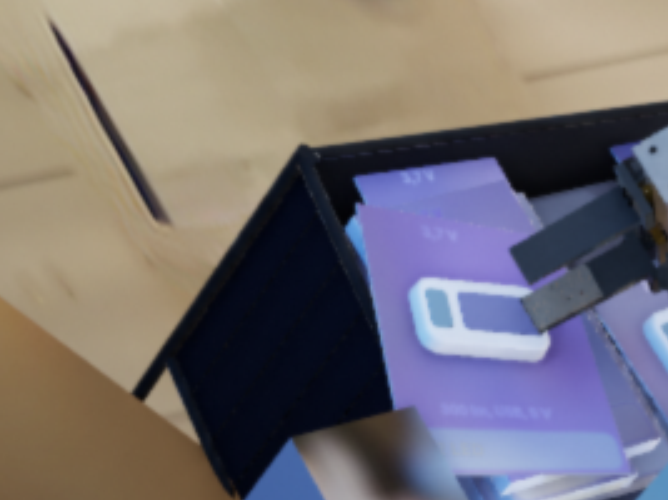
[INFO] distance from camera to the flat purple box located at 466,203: 2.57 m
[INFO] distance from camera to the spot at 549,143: 2.66 m
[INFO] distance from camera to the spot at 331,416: 2.57 m
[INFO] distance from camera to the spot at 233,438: 2.66 m
